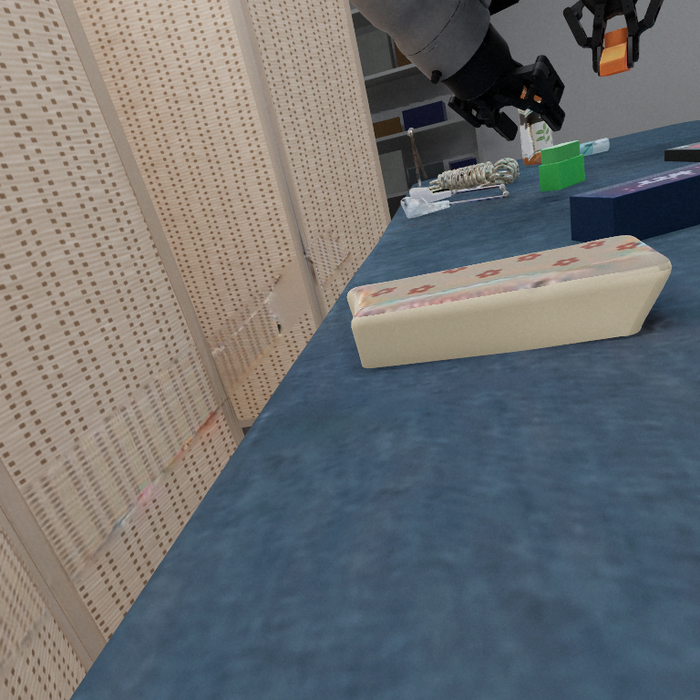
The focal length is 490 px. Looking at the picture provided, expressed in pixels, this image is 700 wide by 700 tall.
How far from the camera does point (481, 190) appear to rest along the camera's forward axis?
843 mm

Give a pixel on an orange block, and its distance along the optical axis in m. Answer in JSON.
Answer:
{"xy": [614, 57], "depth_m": 0.683}

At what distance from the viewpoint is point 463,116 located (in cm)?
65.3

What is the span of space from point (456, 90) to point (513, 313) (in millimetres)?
441

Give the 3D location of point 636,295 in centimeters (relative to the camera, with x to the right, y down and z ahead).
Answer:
(12.9, -2.4, 21.9)

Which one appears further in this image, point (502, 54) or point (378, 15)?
point (502, 54)

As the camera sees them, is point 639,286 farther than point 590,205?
No

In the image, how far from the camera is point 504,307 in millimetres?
232

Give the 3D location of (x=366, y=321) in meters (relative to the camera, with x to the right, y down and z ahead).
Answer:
(0.008, -0.014, 0.245)

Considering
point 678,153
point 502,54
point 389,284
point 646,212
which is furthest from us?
point 678,153

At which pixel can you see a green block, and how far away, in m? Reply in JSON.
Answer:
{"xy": [563, 174], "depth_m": 0.670}

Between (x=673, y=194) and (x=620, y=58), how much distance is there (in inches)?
18.13

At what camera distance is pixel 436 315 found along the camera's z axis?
239 mm

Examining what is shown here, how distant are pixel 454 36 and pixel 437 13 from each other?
0.03 metres

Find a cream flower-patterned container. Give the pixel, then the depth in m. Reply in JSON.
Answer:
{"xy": [486, 293], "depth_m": 0.235}

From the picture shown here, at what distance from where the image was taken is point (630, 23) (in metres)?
0.68

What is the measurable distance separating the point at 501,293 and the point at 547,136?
3.310 feet

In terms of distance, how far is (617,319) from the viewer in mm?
222

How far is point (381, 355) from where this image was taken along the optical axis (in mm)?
251

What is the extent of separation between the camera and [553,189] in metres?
0.68
